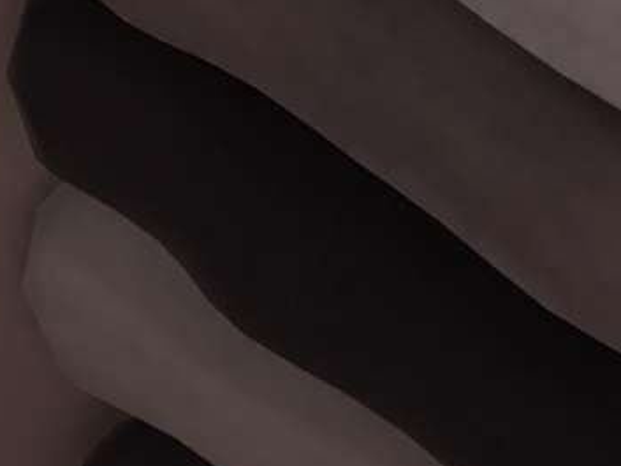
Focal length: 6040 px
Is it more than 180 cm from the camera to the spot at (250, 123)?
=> No.
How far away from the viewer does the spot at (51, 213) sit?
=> 125.6 cm.
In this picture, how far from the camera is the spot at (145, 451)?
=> 125.6 cm.
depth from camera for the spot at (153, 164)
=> 118.3 cm.
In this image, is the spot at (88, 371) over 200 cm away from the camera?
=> No.
